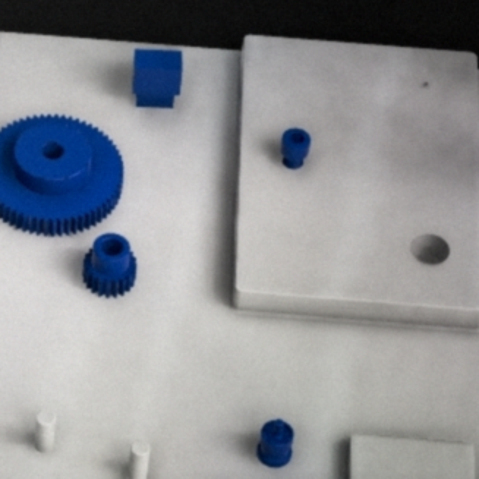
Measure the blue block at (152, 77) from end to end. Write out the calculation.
True size ~ 2.2 cm
Edge pixels: (131, 77), (181, 79)
Apparent size = sqrt((181 - 131)**2 + (79 - 77)**2) = 50 px
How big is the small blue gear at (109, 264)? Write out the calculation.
True size ~ 2.7 cm
Edge pixels: (109, 232), (109, 296)
Apparent size = 296 - 232 = 64 px
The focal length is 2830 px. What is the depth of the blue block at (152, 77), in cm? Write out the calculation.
Distance = focal length * true size / apparent size = 2830 * 2.2 / 50 = 124.5 cm
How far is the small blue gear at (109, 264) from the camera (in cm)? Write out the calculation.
Distance = focal length * true size / apparent size = 2830 * 2.7 / 64 = 119.4 cm
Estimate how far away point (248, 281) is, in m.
1.177
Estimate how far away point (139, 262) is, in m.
1.199
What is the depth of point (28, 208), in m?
1.203
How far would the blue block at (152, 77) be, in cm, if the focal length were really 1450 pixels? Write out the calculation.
Distance = focal length * true size / apparent size = 1450 * 2.2 / 50 = 63.8 cm
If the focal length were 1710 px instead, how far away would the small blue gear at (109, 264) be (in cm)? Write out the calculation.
Distance = focal length * true size / apparent size = 1710 * 2.7 / 64 = 72.1 cm
